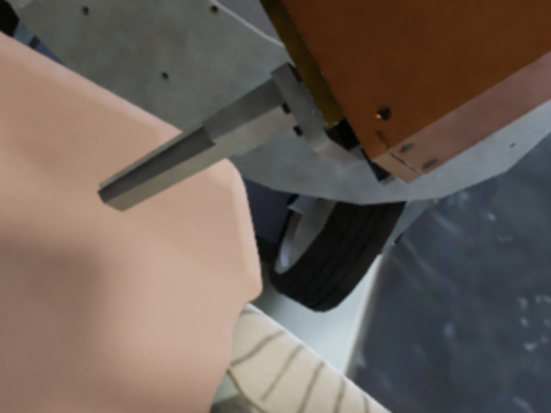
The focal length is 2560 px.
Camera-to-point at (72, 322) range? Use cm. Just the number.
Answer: 95
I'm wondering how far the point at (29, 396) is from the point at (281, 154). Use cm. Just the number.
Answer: 82
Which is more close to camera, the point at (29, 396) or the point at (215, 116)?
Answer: point at (215, 116)
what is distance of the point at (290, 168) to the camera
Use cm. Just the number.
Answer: 175
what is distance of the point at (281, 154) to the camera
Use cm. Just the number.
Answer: 174
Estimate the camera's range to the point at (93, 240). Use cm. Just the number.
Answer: 97
